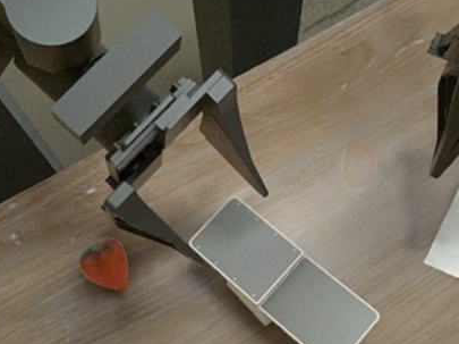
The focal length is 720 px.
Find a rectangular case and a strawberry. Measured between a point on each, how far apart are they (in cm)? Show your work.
Rectangular case: at (297, 307), depth ≈ 59.8 cm
Strawberry: at (96, 259), depth ≈ 64.0 cm
Difference across the image ≈ 17.8 cm
Depth difference = 64.0 − 59.8 = 4.2 cm
Distance = √(difference across the image² + depth difference²) = √(17.8² + 4.2²) = 18.3 cm
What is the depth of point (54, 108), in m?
0.43
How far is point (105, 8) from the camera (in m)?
1.77
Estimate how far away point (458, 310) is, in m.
0.66
